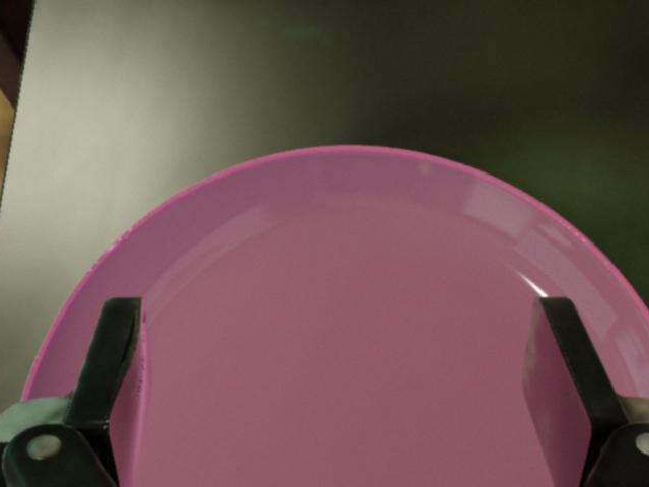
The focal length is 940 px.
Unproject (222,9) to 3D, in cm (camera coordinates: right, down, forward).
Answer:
(-3.5, -8.0, 31.8)

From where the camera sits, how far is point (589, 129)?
30.4 centimetres

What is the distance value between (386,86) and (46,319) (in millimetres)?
132

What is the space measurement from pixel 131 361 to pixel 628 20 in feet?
0.758

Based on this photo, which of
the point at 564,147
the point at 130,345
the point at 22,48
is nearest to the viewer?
the point at 130,345

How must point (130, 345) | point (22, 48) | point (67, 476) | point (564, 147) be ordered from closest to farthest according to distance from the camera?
point (67, 476), point (130, 345), point (564, 147), point (22, 48)

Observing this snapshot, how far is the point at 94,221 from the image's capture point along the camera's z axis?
295 mm

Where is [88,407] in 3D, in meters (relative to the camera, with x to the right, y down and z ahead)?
(-0.036, 0.025, 0.143)

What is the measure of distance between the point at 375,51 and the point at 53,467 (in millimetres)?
215

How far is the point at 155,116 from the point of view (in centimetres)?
30.6

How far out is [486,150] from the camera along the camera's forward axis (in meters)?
0.302

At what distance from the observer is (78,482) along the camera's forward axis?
126 mm

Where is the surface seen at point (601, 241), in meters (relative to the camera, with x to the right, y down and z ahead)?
(0.086, 0.000, 0.292)

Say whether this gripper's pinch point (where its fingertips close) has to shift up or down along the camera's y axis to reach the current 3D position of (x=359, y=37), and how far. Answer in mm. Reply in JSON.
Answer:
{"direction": "up", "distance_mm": 83}

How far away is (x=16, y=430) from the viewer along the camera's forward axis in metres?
0.143

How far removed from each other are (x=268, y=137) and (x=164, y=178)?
36 millimetres

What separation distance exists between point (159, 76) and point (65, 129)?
3.6cm

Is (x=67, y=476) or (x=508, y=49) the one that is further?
(x=508, y=49)

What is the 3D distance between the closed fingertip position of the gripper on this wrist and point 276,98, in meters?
0.138

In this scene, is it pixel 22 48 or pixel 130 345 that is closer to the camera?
pixel 130 345

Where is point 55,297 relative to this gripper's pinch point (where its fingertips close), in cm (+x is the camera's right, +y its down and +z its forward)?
(-8.5, 0.3, 10.2)

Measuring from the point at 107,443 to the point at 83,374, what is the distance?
0.014m

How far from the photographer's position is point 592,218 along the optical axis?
295 mm

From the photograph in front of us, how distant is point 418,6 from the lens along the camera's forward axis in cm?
31.8

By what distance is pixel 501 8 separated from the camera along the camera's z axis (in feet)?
1.043

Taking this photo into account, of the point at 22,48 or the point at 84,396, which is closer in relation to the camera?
the point at 84,396

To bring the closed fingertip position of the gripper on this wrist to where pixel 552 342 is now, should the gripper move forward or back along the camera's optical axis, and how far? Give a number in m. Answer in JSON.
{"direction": "back", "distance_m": 0.023}
